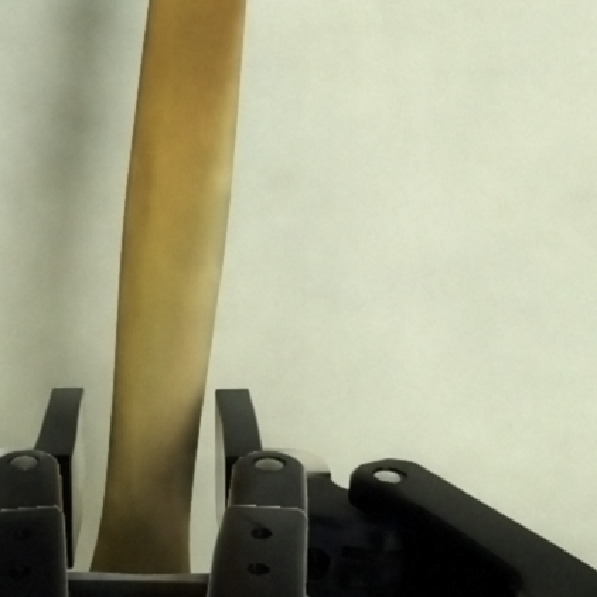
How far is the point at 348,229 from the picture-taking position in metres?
0.321

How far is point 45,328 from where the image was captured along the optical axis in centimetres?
32.2

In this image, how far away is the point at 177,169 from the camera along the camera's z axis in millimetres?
213

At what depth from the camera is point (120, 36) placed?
342 millimetres

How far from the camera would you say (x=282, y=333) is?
1.036ft

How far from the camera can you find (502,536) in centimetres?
14.1

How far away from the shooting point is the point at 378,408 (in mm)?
309

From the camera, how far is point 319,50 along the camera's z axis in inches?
13.16

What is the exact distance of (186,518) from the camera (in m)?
0.200
